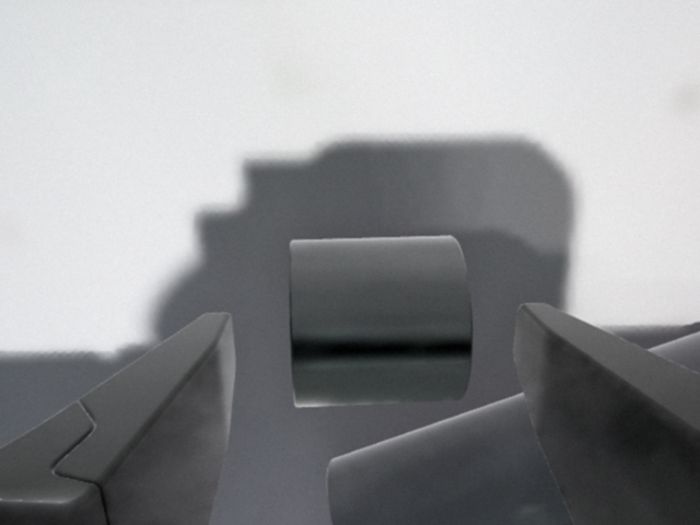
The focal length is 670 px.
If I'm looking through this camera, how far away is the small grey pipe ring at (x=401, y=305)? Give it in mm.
Roughly 103 mm.
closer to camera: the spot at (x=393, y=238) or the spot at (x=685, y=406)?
The spot at (x=685, y=406) is closer.
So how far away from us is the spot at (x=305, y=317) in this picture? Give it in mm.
Roughly 102 mm from the viewpoint.
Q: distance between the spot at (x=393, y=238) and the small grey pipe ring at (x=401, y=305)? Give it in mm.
That's roughly 15 mm.
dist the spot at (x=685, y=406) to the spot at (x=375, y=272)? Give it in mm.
They're about 48 mm apart.
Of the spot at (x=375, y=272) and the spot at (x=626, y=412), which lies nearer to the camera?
The spot at (x=626, y=412), it seems.
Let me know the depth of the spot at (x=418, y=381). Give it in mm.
It's 106 mm away.
